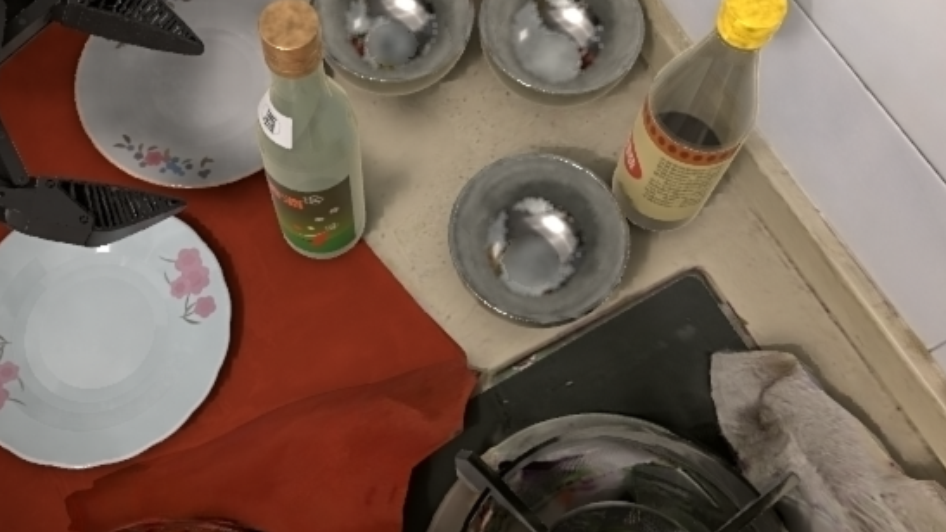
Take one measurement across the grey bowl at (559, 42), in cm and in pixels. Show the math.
Real span: about 11.3 cm
Edges: (479, 30), (644, 30)
Span in pixels = 644 - 479 = 165 px
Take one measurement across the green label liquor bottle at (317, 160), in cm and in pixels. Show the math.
Real span: about 5.6 cm
Edges: (264, 171), (359, 152)
Span in pixels = sqrt((359 - 264)^2 + (171 - 152)^2) = 97 px
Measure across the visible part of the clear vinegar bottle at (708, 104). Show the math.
Real span: about 6.2 cm
Edges: (653, 77), (753, 127)
Span in pixels = sqrt((753 - 653)^2 + (127 - 77)^2) = 112 px
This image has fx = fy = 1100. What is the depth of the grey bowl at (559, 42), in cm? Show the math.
Distance from the camera = focal length * real span / span in pixels = 1100 * 11.3 / 165 = 75.3 cm
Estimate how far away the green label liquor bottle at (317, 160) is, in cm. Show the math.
Distance from the camera = focal length * real span / span in pixels = 1100 * 5.6 / 97 = 63.5 cm
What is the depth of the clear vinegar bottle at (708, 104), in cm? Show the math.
Distance from the camera = focal length * real span / span in pixels = 1100 * 6.2 / 112 = 60.9 cm
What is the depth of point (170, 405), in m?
0.672
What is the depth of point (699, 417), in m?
0.681
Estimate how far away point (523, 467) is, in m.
0.650
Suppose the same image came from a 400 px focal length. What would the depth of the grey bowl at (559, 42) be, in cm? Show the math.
Distance from the camera = focal length * real span / span in pixels = 400 * 11.3 / 165 = 27.4 cm
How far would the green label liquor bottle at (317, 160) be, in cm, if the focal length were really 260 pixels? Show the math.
Distance from the camera = focal length * real span / span in pixels = 260 * 5.6 / 97 = 15.0 cm
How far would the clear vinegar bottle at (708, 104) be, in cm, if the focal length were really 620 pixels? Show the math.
Distance from the camera = focal length * real span / span in pixels = 620 * 6.2 / 112 = 34.3 cm
